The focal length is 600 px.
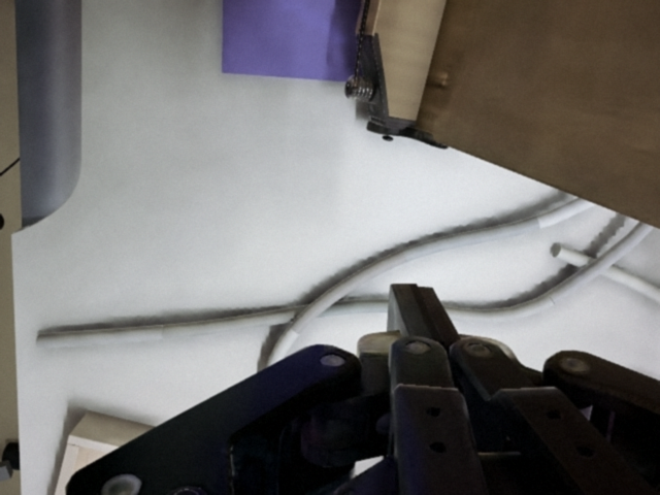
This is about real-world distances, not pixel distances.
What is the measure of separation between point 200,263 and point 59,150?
0.09 metres

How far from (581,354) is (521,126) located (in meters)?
0.12

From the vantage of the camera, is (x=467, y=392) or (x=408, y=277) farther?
(x=408, y=277)

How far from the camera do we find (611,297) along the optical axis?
0.34 metres

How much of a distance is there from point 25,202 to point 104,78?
8.3 cm

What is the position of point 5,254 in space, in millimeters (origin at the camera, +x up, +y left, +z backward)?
(-12, 576, -1058)

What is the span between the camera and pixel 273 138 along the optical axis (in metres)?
0.30

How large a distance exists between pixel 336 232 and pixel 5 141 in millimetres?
883

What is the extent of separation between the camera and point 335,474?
11.9 cm

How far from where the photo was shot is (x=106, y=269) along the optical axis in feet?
1.06

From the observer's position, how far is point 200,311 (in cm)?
33.3

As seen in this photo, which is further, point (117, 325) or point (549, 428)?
point (117, 325)

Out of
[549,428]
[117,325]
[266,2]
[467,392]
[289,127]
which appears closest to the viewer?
[549,428]

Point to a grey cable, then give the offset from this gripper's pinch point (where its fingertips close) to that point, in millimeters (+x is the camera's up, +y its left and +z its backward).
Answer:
(149, 333), offset (-26, 120, -150)

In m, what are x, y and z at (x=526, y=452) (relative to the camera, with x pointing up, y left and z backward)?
(-0.032, -0.030, -0.092)

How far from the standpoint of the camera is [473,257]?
332 millimetres

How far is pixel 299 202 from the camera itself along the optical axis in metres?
0.32

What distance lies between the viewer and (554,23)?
8.17 inches
